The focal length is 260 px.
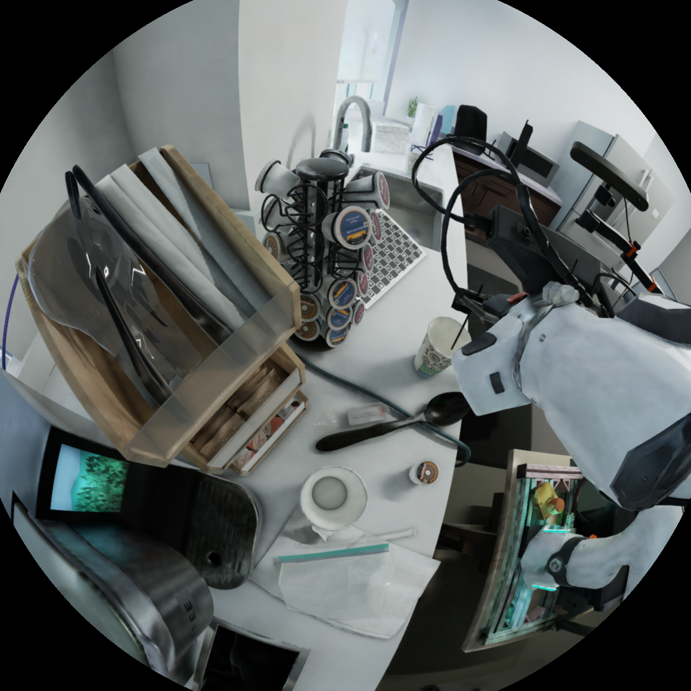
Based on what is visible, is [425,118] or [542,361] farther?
[425,118]

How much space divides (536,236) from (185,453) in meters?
0.37

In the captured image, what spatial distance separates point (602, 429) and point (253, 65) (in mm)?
718

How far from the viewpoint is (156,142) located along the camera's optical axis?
41.3cm

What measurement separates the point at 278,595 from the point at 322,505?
191 millimetres

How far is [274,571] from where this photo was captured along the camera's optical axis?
303mm

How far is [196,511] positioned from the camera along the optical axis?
0.31 meters

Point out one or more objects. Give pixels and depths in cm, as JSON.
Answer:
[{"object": "clear plastic zip bag", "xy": [303, 580], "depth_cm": 28.4}, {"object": "black spoon", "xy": [449, 404], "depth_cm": 48.1}, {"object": "black coffee pod carousel", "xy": [319, 165], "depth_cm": 25.6}]

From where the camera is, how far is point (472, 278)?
1976 millimetres

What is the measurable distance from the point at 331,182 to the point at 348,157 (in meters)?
0.05

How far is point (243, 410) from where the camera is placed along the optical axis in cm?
27.7

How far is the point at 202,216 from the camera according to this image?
169 millimetres

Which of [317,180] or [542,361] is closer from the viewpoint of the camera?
[542,361]

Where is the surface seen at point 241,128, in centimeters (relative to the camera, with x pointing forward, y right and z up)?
(38.4, -22.1, 46.1)

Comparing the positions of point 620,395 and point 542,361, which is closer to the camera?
point 620,395

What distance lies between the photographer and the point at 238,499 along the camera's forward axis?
0.33 metres

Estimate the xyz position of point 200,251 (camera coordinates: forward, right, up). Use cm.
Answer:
(17.3, -11.4, 7.4)

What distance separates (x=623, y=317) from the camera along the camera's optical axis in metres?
0.10
